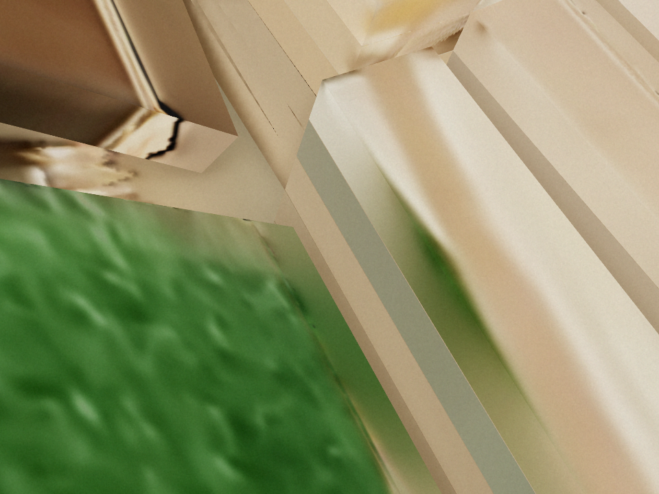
quick q: the wooden plank near x=614, y=429 farther from cam than point x=96, y=337? Yes
Between point x=453, y=210 and point x=658, y=489, which is further from where the shot was taken? point x=453, y=210
For this image, determine the depth of point x=505, y=169. [m] Just the number. 0.261
